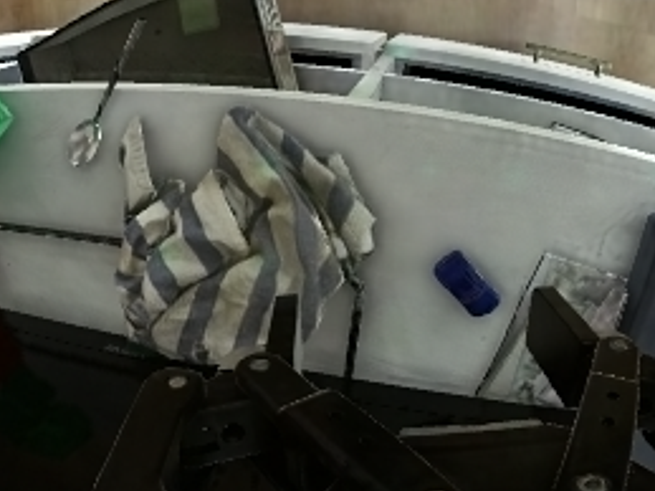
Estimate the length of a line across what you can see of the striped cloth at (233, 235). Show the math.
Actual size ≈ 22.1 cm
Endpoints: (124, 231), (371, 241)
Size in pixels = √((371 - 124)² + (241 - 231)²) = 247 px
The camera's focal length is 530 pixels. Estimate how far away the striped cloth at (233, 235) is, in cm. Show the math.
Depth = focal length · actual size / size in pixels = 530 · 22.1 / 247 = 47.4 cm
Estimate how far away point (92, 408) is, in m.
0.448
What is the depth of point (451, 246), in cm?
46.1
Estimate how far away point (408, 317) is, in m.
0.508
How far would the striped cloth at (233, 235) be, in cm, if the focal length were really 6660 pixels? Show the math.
Depth = focal length · actual size / size in pixels = 6660 · 22.1 / 247 = 595.9 cm
